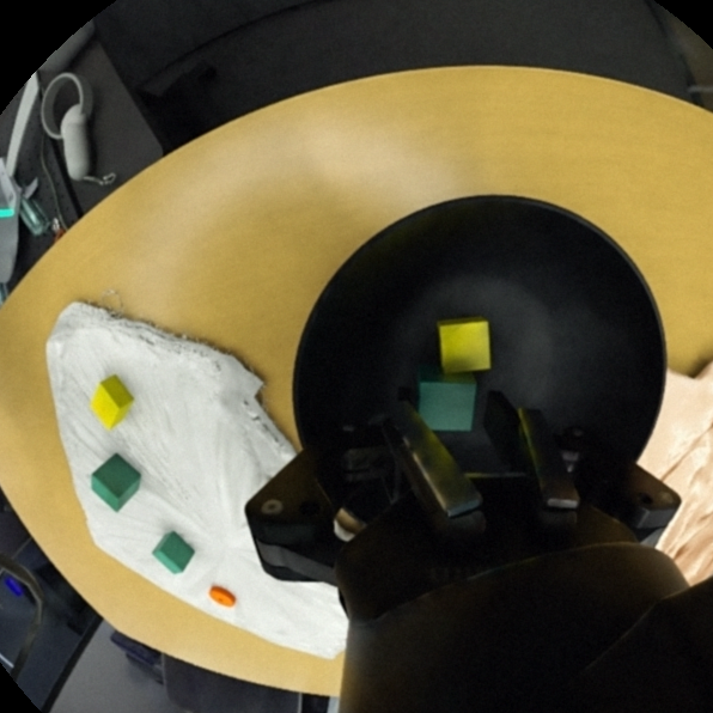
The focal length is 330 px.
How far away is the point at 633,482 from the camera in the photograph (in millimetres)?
72

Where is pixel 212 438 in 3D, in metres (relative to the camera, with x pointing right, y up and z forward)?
(-0.112, -0.060, 0.228)

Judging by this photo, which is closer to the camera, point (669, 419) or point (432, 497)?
point (432, 497)

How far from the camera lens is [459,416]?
0.160m

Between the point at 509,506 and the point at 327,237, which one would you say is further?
the point at 327,237

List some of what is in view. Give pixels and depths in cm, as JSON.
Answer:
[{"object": "yellow block", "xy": [461, 354], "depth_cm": 16.4}, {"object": "light grey handle", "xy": [86, 172], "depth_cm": 25.8}, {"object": "green block", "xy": [434, 391], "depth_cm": 15.9}]

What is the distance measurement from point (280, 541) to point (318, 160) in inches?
7.20

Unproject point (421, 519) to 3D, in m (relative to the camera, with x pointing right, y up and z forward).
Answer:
(0.016, -0.041, 0.073)

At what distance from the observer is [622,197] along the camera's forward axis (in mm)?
136

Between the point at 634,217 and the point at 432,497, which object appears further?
the point at 634,217

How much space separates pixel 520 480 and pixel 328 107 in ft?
0.682

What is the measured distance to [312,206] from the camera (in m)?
0.172

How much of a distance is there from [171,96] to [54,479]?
1289 millimetres

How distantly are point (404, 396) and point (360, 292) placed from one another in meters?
0.052

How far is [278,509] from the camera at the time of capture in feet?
0.245

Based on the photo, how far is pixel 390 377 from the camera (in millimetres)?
189

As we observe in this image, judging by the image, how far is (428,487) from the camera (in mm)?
77

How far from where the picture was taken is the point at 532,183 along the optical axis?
0.484 feet
